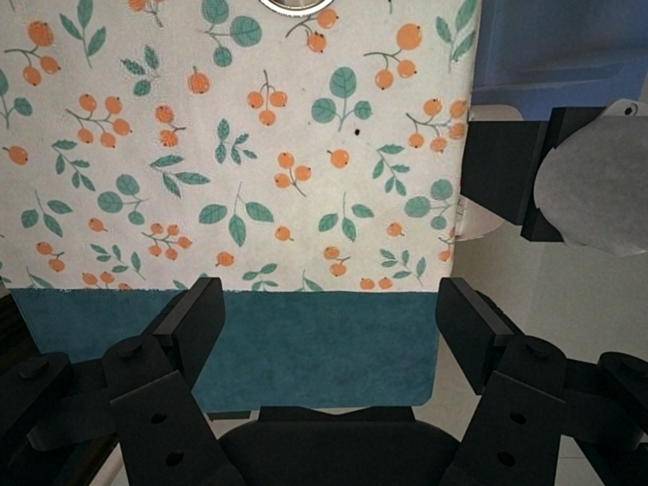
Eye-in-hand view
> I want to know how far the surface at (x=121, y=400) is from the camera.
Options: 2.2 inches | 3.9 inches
2.2 inches
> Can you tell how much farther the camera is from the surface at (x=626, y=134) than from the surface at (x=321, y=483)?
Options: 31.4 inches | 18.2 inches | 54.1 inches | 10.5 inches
10.5 inches
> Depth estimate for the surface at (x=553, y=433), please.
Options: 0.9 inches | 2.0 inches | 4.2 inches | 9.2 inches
2.0 inches
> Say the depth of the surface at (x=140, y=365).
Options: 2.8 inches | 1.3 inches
2.8 inches
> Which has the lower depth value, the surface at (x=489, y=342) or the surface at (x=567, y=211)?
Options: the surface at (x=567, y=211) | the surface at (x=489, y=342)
the surface at (x=489, y=342)
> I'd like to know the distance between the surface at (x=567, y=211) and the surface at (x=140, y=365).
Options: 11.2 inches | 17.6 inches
17.6 inches
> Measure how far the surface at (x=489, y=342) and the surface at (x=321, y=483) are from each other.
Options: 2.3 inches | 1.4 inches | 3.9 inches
2.3 inches
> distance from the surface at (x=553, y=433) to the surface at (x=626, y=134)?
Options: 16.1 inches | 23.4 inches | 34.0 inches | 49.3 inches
16.1 inches
